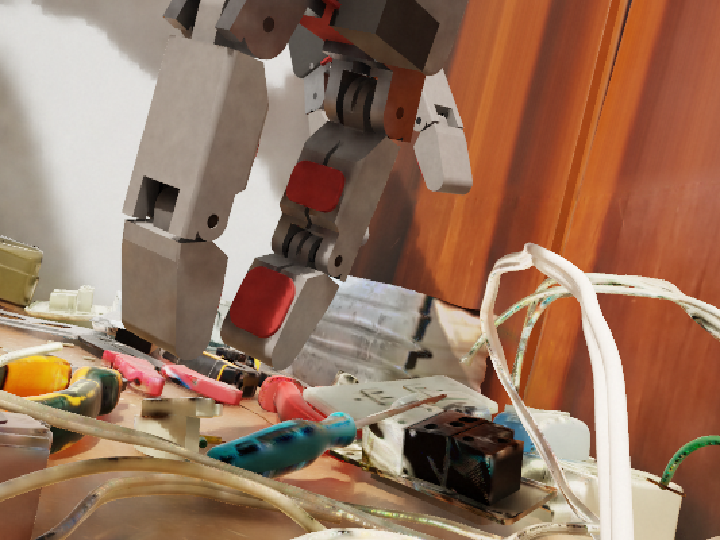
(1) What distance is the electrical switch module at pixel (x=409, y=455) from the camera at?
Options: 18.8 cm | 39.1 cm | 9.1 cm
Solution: 39.1 cm
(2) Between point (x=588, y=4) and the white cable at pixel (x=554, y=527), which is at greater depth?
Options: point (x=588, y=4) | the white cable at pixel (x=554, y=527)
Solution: point (x=588, y=4)
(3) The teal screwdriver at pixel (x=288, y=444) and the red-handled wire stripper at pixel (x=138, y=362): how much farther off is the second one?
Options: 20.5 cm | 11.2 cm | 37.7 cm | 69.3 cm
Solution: 20.5 cm
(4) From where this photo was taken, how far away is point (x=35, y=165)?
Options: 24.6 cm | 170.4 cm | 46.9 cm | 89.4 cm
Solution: 89.4 cm
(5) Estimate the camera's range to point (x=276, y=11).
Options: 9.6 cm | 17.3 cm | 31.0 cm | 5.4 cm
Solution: 31.0 cm
